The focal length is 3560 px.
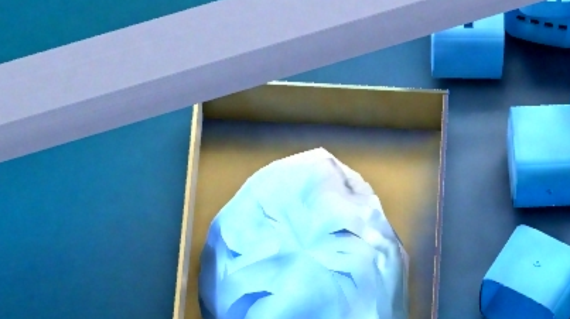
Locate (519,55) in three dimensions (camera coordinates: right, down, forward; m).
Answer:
(0.220, -0.098, 3.333)

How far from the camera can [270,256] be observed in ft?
10.244

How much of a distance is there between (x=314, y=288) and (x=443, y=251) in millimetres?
166

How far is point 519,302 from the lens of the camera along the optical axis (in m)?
3.189

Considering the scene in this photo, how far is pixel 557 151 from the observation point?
318.8 cm

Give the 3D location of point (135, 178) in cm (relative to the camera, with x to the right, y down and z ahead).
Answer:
(-13.7, 1.7, 326.4)

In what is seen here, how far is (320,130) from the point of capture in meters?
3.286

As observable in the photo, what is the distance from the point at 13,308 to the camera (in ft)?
10.474

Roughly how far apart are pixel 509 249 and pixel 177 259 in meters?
0.307

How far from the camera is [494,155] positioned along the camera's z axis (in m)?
3.274

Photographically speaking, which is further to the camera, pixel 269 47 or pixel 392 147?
pixel 392 147

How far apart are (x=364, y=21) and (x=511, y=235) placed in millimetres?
1241

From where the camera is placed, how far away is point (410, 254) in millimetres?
3214

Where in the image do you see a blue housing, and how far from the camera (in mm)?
(538,167), 3184 mm

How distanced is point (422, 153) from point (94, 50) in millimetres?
1300

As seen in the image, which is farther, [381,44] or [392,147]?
[392,147]

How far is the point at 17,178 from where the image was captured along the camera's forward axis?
3265 millimetres
